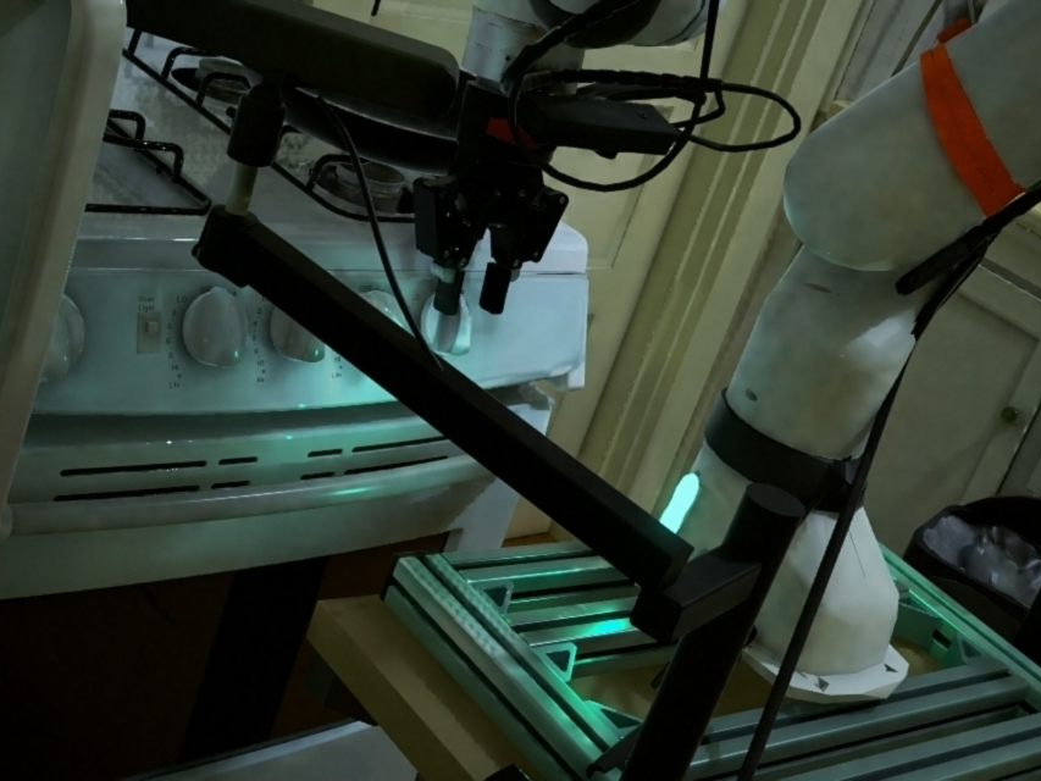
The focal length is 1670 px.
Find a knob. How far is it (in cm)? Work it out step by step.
Pixel: (225, 322)
Edge pixels: (215, 287), (215, 365)
Size in pixels = 365 - 287 = 78 px
Actual size: about 5.5 cm
Distance from the camera = focal length * actual size / size in pixels = 1670 * 5.5 / 78 = 117.8 cm
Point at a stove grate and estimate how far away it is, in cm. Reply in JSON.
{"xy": [131, 142], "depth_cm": 117.4}
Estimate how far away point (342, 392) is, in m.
1.252
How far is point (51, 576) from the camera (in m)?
1.156
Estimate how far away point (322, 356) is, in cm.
120.0
